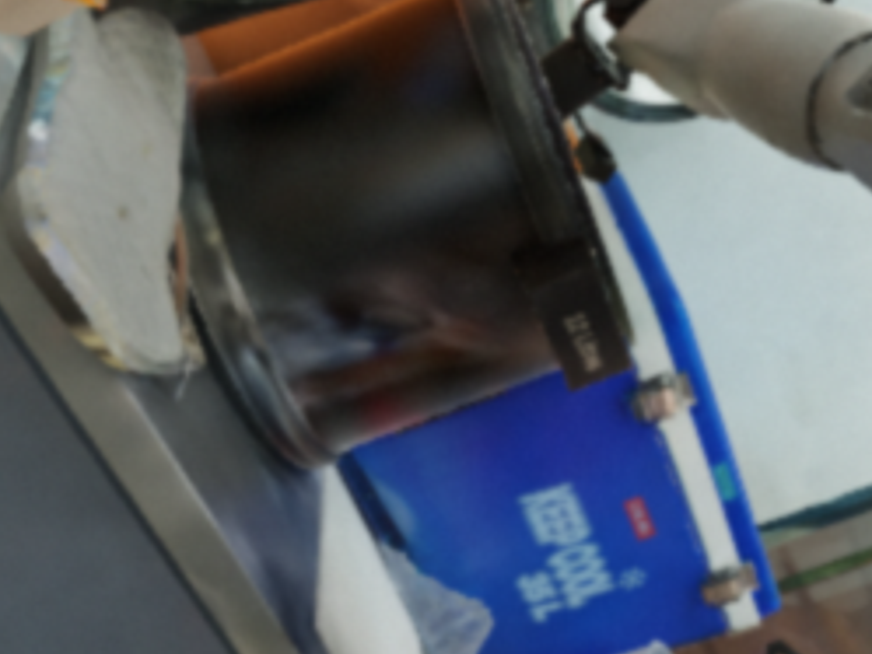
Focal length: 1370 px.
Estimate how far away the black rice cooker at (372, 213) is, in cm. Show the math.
Real span ≈ 34.2 cm
Edges: (308, 40), (447, 415)
Span in the image = sqrt((447 - 308)^2 + (415 - 40)^2) = 400 px
Distance = focal length * real span / span in the image = 1370 * 34.2 / 400 = 117.1 cm
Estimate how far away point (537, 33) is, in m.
1.382
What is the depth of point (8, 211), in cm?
78.5
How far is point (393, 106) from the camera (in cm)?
108.2
